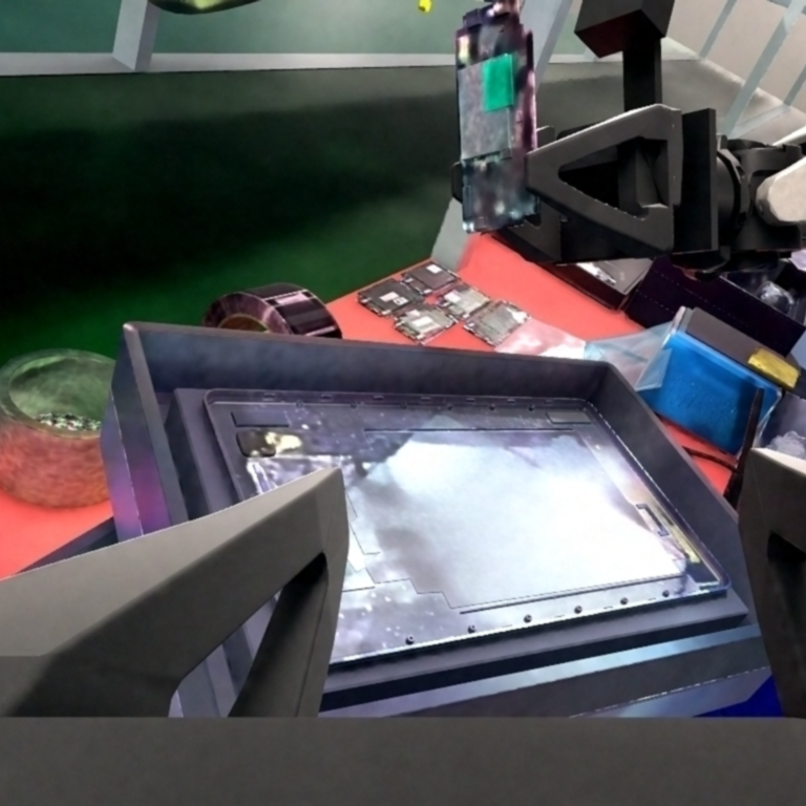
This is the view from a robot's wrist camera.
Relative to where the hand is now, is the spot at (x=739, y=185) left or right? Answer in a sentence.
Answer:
To bring the tool in line with the spot at (x=739, y=185), nudge it right.
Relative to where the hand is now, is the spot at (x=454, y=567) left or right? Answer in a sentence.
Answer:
To bring the tool in line with the spot at (x=454, y=567), nudge it left.
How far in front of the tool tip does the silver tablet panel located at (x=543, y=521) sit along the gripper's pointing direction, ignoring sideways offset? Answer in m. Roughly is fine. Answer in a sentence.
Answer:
The axial distance from the jaws to the silver tablet panel located at (x=543, y=521) is 0.25 m.
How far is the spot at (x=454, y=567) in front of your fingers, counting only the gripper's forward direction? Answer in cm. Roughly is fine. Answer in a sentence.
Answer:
Moving straight along its axis, the tool tip reaches the level of the spot at (x=454, y=567) after 19 cm.
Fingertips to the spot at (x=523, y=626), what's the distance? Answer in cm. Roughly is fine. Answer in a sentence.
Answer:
Distance from the claw tips to the spot at (x=523, y=626) is estimated at 24 cm.
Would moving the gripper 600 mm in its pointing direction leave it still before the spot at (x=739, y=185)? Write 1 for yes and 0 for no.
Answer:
0
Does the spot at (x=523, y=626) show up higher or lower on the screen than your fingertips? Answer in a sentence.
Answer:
In the photo, the spot at (x=523, y=626) appears lower than the fingertips.
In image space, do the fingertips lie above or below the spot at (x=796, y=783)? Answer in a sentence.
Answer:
The fingertips appear above the spot at (x=796, y=783) in the image.
